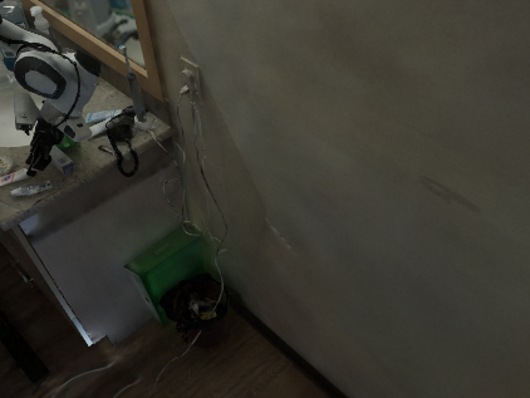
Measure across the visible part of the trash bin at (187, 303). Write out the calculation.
Actual span ≈ 29.2 cm
Edge pixels: (182, 280), (221, 340)
Span in pixels = √((221 − 182)² + (340 − 280)²) = 72 px
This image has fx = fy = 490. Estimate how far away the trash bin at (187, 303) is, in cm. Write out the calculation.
Depth = focal length × actual span ÷ span in pixels = 490 × 29.2 ÷ 72 = 198.7 cm
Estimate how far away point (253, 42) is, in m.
1.015
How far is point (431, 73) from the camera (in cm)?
75.5
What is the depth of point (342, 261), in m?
1.251
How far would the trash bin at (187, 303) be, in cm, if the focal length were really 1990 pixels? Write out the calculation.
Depth = focal length × actual span ÷ span in pixels = 1990 × 29.2 ÷ 72 = 807.1 cm
